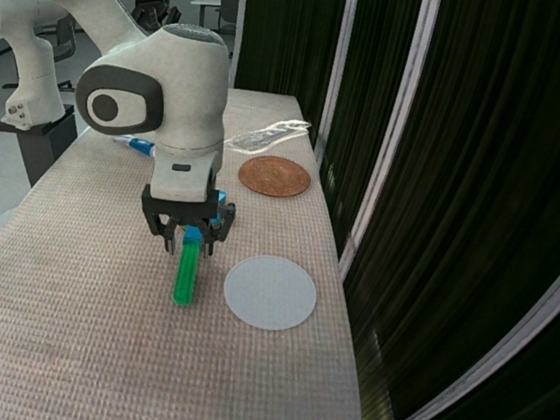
1. Depth-wise, how much farther is the spot at pixel (466,97) than the spot at pixel (167,100)? Measure in mm. Format: JSON
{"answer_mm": 121}
2. Estimate the distance between the camera and the brown round woven coaster located at (252,174). Measure in mm. Format: JSON
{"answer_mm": 762}
3. I'm trying to tell which is farther from the camera, the flat round disc located at (263,278) or the spot at pixel (531,175). Format: JSON
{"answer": "flat round disc located at (263,278)"}
4. Range to the spot at pixel (211,227)? Measure in mm. Format: JSON
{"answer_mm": 522}
5. What's the camera depth reading for the spot at pixel (534,84)? Measure in mm. Format: JSON
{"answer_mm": 322}
